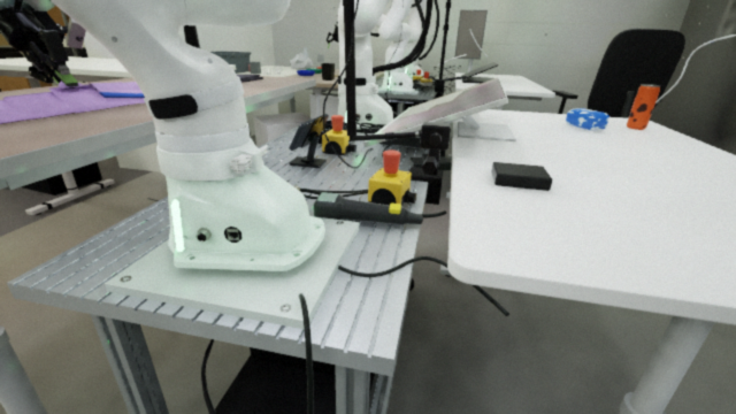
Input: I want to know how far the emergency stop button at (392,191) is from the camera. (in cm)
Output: 66.6 centimeters
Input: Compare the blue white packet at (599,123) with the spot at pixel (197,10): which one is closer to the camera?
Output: the spot at pixel (197,10)
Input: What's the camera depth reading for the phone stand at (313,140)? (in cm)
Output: 87.6 centimeters
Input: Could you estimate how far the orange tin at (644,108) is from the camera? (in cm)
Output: 115.1 centimeters
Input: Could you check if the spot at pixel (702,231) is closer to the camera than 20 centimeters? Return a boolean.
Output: false
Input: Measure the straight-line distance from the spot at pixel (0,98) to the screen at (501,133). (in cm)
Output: 127.9 centimeters
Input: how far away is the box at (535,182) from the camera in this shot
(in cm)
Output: 66.2 centimeters
